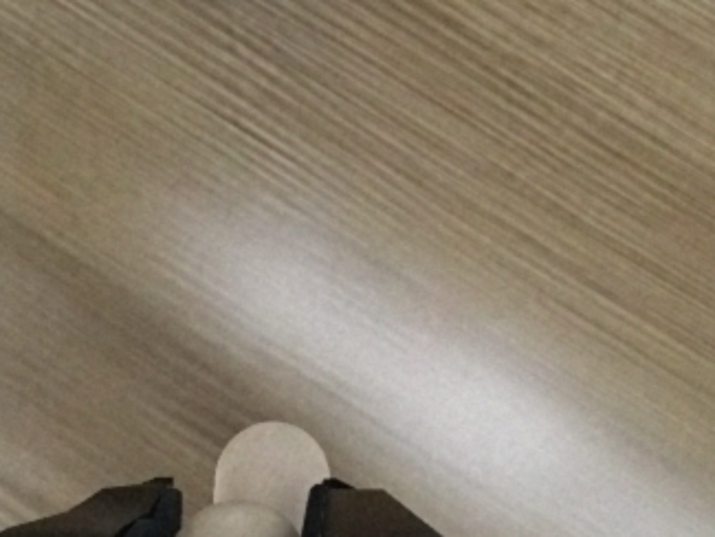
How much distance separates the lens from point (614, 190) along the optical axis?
193 mm

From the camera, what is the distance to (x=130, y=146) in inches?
7.40

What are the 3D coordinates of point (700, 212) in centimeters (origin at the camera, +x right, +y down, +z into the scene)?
(10.2, -1.7, 19.4)

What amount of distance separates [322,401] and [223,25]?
11.8 centimetres

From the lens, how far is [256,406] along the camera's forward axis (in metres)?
0.183

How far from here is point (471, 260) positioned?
0.189m

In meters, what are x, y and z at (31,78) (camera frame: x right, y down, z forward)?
(-0.100, -0.058, 0.189)

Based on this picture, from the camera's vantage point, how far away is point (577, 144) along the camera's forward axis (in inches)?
7.63

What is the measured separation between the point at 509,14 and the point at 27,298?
0.555 feet

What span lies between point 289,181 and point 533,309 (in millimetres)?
81

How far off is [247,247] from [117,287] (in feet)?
0.130

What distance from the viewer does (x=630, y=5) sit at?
19.9 cm

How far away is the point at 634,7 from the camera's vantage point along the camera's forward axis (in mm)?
199

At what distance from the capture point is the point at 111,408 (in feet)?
0.594

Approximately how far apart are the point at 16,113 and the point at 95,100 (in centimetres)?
2.4

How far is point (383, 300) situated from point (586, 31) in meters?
0.105

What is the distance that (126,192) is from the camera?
0.612 ft

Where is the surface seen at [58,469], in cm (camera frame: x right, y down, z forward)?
(-8.5, 5.7, 17.9)
